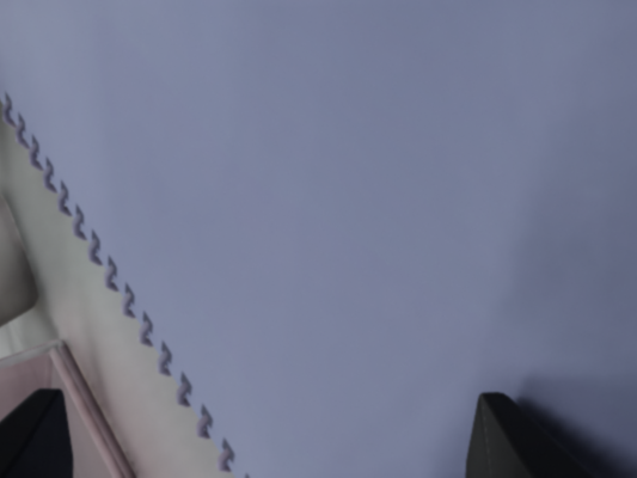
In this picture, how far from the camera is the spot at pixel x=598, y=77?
8.6 centimetres.

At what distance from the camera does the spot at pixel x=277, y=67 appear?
13.2 centimetres.

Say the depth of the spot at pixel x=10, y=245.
33.2 centimetres.

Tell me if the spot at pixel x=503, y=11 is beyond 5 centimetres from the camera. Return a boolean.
True

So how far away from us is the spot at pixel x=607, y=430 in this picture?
10.0 centimetres.

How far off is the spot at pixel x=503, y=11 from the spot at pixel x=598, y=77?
1.3 centimetres.

